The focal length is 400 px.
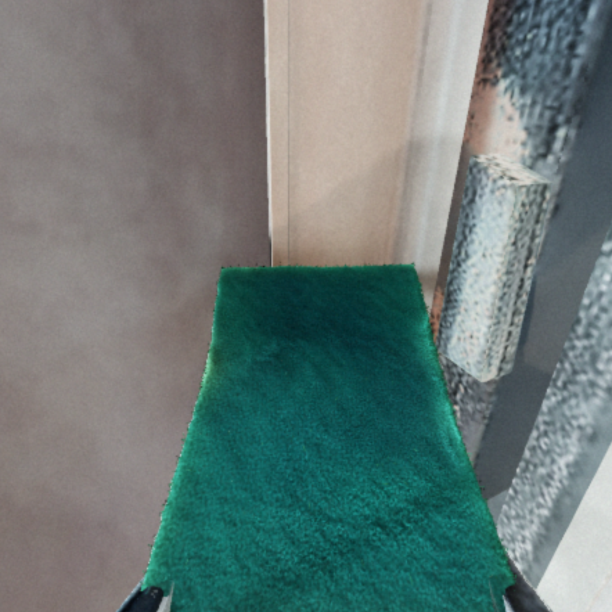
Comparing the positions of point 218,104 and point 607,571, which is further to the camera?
point 218,104

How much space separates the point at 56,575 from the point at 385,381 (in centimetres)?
22.5

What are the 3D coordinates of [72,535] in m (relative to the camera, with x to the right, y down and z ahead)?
(-0.116, 0.114, 0.219)

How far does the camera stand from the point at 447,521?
83mm

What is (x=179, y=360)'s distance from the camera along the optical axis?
7.71 inches

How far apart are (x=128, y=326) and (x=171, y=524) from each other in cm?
10.9

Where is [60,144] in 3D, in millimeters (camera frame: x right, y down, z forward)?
(-82, -54, 136)

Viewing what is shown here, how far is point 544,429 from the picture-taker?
0.117m

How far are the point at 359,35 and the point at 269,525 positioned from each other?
13.7 centimetres

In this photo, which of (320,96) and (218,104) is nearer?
(320,96)

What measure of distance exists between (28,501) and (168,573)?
16.0 cm

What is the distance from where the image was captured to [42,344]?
0.543ft

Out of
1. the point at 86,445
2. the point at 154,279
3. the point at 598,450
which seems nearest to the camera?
the point at 598,450

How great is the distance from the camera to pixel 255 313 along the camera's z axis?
12.6 cm

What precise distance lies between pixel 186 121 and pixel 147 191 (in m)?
0.030

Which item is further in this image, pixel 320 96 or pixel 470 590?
pixel 320 96

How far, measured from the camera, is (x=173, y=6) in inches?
5.07

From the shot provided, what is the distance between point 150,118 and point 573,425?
16.6 centimetres

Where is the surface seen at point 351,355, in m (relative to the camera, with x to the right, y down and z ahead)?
(0.013, 0.013, 0.114)

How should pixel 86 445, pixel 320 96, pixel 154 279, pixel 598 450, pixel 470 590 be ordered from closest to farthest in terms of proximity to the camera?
1. pixel 470 590
2. pixel 598 450
3. pixel 320 96
4. pixel 154 279
5. pixel 86 445

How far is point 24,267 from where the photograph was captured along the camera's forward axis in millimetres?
150

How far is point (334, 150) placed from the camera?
0.448ft

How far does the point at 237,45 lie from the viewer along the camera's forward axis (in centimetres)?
14.1
